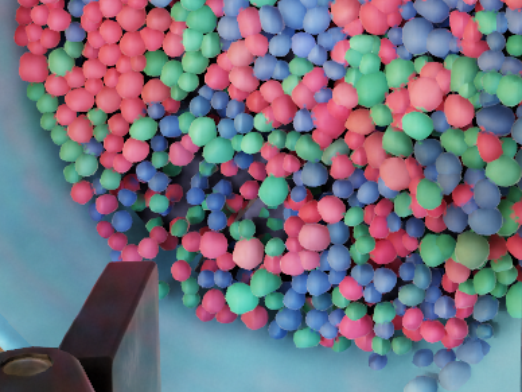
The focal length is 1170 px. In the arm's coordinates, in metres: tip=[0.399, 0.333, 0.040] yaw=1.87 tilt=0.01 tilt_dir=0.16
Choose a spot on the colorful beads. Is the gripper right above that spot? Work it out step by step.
Colorful beads: at (297, 28)
Spot straight below the gripper: (330, 160)
Error right in the image ≈ -0.008 m
Error up in the image ≈ 0.029 m
Image right, in the arm's axes = (cos(yaw), sin(yaw)) = (cos(1.87), sin(1.87)) = (-0.295, 0.956)
Image up, in the arm's axes = (-sin(yaw), cos(yaw)) = (-0.956, -0.295)
Move = error right × image right + error up × image up = -0.008 × (-0.295, 0.956) + 0.029 × (-0.956, -0.295) = (-0.025, -0.016) m
Goal = tip + move = (0.399, 0.333) + (-0.025, -0.016) = (0.374, 0.317) m
Length of the move = √((-0.025)² + (-0.016)²) = 0.030 m
Lined up (within 0.02 m)? 0.030 ≥ 0.02, so no
